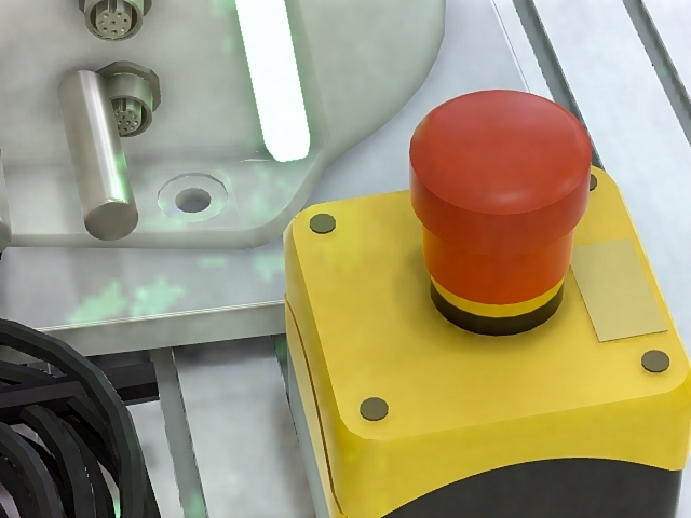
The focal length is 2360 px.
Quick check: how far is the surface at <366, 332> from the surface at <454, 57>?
0.146 m
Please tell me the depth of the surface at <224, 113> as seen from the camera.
0.577 m
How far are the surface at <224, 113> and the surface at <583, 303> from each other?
0.118 m
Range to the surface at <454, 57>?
0.625 m
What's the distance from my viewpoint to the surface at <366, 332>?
0.499 m
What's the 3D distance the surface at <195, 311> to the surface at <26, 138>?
0.063 m
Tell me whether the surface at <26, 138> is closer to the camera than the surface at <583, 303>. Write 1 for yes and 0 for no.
0
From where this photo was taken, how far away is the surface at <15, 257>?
0.571 m
